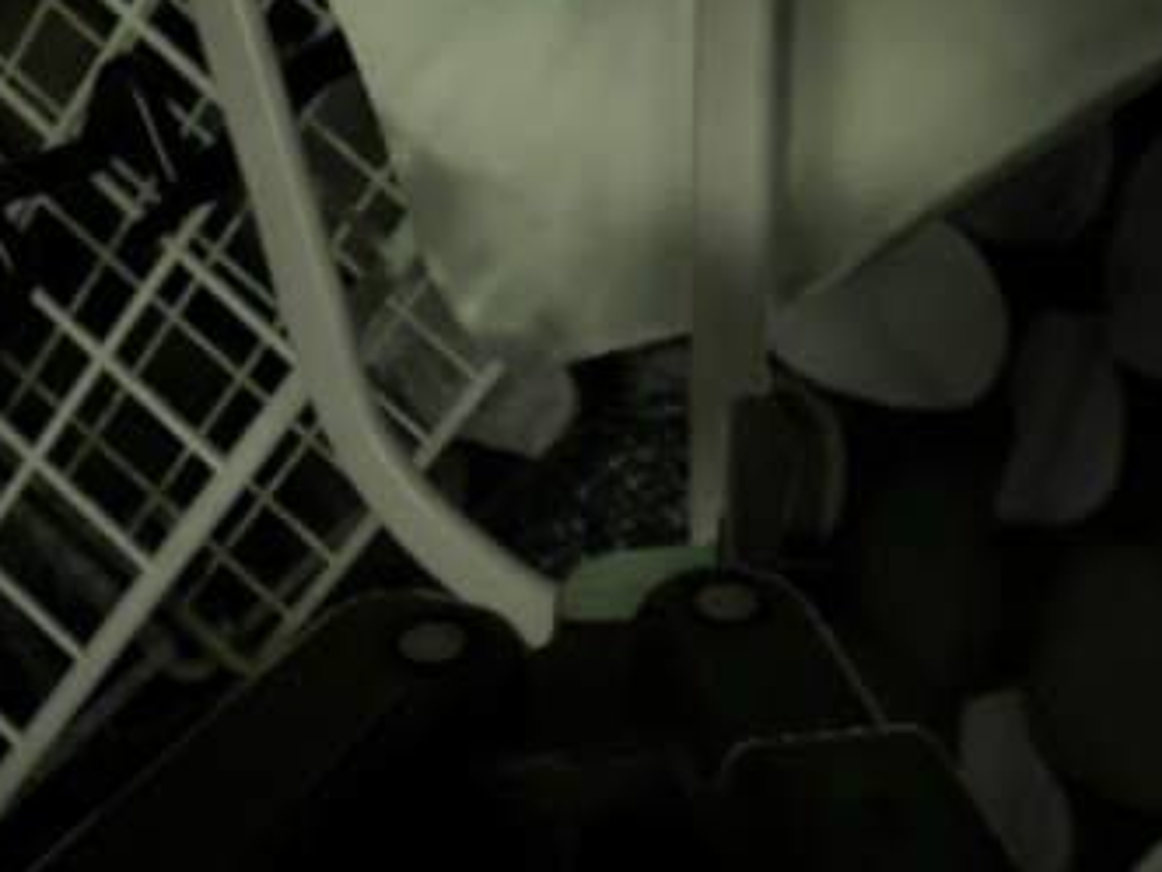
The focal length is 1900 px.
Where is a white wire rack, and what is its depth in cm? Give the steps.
Position in the image: (316, 593)
Opposite edges: (228, 536), (318, 604)
Size in pixels = sqrt((318 - 228)**2 + (604 - 536)**2) = 113 px
Real size ~ 3.4 cm
Depth = focal length * real size / size in pixels = 1900 * 3.4 / 113 = 57.2 cm
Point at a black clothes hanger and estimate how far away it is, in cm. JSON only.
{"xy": [138, 82], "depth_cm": 29.8}
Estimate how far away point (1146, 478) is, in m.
0.618
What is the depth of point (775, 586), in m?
0.123
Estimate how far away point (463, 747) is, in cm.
10.8
